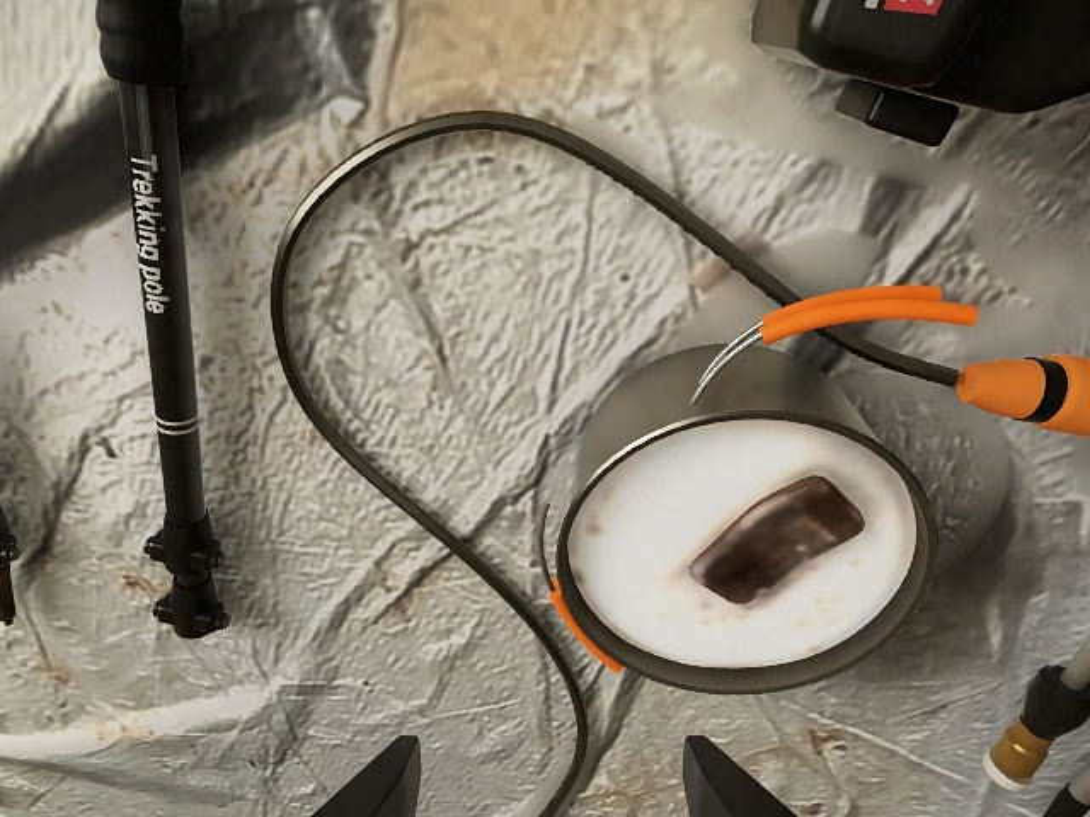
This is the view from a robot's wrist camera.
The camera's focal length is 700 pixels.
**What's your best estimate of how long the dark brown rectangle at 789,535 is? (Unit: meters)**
Roughly 0.058 m

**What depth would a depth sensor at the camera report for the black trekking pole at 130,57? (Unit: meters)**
Roughly 0.213 m

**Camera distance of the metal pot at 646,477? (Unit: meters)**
Roughly 0.233 m

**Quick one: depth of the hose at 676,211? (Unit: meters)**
Roughly 0.238 m

